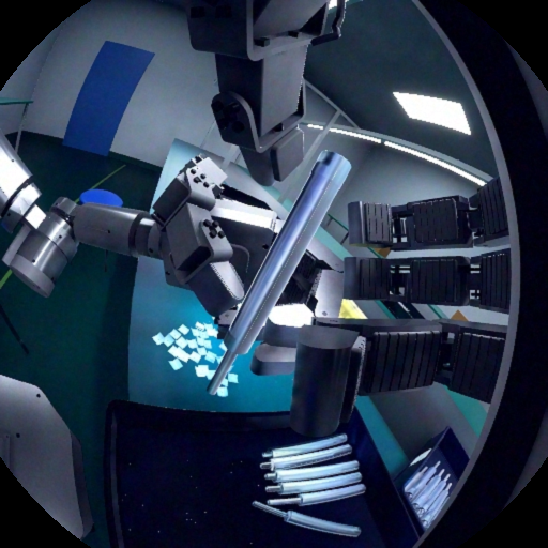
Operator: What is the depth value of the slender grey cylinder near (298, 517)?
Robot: It's 13.9 centimetres away.
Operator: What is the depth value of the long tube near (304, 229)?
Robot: It's 10.1 centimetres away.
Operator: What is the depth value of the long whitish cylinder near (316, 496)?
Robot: It's 16.9 centimetres away.
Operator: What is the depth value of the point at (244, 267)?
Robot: It's 19.9 centimetres away.
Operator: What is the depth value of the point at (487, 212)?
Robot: It's 6.2 centimetres away.
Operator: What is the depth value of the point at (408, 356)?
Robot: It's 6.2 centimetres away.
